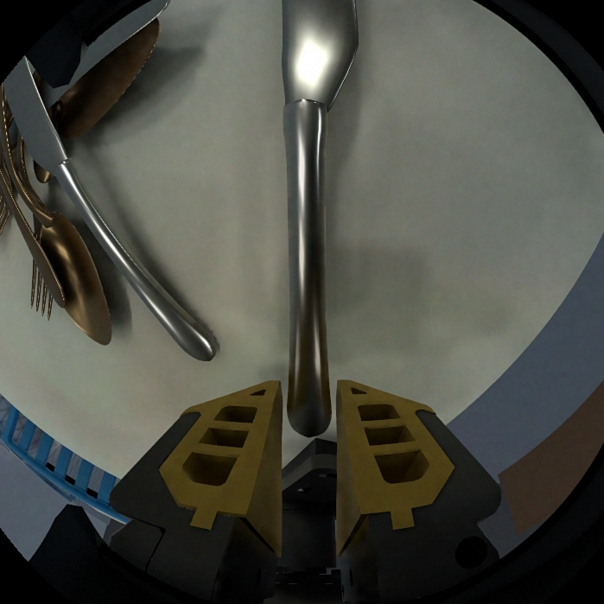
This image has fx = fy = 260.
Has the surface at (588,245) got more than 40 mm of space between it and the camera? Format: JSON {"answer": true}
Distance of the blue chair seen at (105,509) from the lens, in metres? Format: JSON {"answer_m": 0.316}
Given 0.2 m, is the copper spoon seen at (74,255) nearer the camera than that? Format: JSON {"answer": true}
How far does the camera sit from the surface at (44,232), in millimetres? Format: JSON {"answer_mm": 82}
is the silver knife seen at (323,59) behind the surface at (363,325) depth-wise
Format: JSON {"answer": false}
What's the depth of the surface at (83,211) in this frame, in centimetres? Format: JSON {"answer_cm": 7.1}
